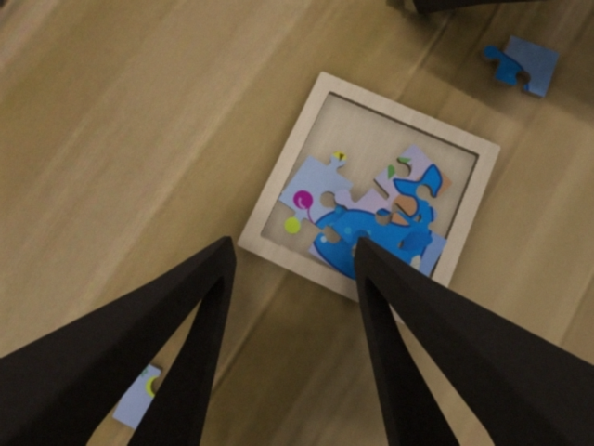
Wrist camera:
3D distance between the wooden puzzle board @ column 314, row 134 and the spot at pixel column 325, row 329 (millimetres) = 107
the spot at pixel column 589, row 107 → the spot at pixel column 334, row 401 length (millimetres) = 222
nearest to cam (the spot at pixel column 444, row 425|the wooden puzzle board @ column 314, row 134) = spot at pixel column 444, row 425
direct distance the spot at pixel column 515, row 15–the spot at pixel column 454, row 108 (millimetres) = 75
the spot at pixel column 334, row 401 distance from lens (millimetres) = 109
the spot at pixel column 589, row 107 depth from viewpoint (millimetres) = 125
